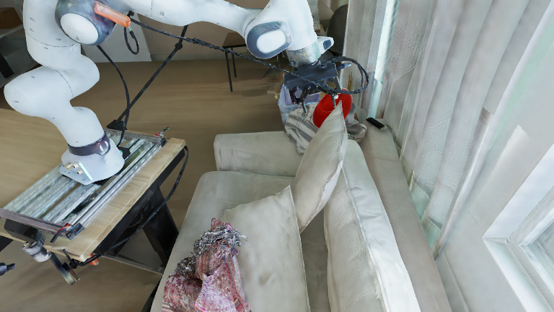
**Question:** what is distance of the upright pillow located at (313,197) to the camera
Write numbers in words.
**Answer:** One thousand fifty-nine millimetres.

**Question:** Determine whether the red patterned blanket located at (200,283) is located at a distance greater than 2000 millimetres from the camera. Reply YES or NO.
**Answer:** NO.

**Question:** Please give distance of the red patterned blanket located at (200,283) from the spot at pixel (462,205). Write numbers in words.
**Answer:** Eight hundred forty-nine millimetres.

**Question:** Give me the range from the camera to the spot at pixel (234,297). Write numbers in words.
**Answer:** Nine hundred millimetres.

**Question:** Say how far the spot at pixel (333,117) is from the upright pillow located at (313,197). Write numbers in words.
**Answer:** Three hundred nine millimetres.

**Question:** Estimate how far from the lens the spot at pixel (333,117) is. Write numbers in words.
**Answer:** One thousand ninety-seven millimetres.

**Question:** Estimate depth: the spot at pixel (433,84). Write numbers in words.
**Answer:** Nine hundred forty-nine millimetres.

